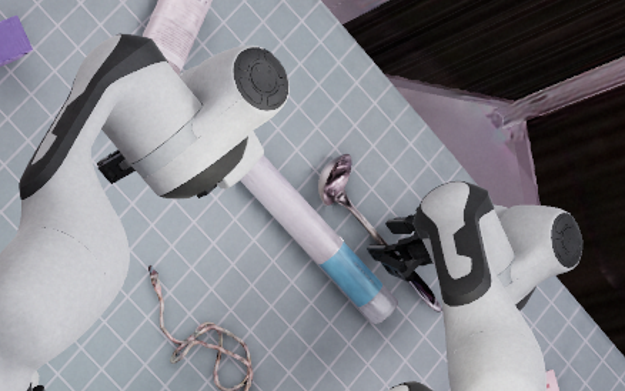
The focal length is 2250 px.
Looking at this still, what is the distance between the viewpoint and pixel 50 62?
2.90 meters

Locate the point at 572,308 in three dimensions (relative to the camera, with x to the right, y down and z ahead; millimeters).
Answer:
(373, 162, 3233)

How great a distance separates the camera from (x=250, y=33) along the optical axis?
10.020 ft

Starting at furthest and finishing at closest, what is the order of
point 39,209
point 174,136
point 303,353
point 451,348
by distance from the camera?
1. point 303,353
2. point 451,348
3. point 174,136
4. point 39,209

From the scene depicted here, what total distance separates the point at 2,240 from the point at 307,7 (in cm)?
57.4

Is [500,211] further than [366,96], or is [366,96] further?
[366,96]

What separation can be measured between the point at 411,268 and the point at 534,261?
0.23 m

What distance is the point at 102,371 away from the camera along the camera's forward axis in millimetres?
2850

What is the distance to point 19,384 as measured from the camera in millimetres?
2056

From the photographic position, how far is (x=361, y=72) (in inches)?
123.29

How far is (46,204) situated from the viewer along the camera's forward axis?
212.4 centimetres

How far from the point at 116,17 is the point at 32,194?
2.773 feet

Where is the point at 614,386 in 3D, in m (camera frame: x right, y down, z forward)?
(0.433, 0.273, 3.243)

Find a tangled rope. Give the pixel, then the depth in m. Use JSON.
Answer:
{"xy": [153, 273], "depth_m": 2.902}

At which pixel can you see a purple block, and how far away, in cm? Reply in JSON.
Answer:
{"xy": [0, 37], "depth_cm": 281.3}

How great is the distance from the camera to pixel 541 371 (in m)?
2.52

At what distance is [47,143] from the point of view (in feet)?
7.16

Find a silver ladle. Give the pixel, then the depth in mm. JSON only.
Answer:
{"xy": [328, 181], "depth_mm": 3065}

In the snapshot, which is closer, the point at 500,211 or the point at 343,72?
the point at 500,211

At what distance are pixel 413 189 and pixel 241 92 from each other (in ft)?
2.91
